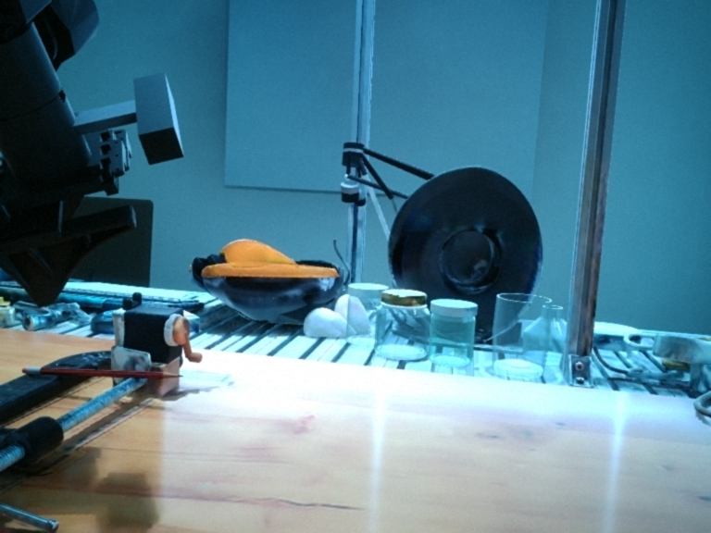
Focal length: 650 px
**Please report how much more distance separates the camera from the clear glass jar at (530, 334) than from the red pencil at (127, 375). Tell me briefly.**
About 16.8 cm.

**The surface at (478, 382) or the surface at (426, 514), farther from camera? Tell me briefly.**
I think the surface at (478, 382).

**Tell me how far into the scene the surface at (477, 277) sits, measured from the camera. Tell me briefly.**
103.9 cm from the camera.

**How far from the camera would you say the surface at (433, 391) is? Tell me briefly.**
It's roughly 74.2 cm from the lens.

**What's the distance to the surface at (295, 505) from the camera position? Tell me briefly.**
46.2 cm from the camera.

**How far into the scene is the surface at (76, 192), counting from the camera? Tell me briefly.**
Approximately 47.1 cm.

**Range to the surface at (226, 303)? Tell me briefly.**
About 103.2 cm.

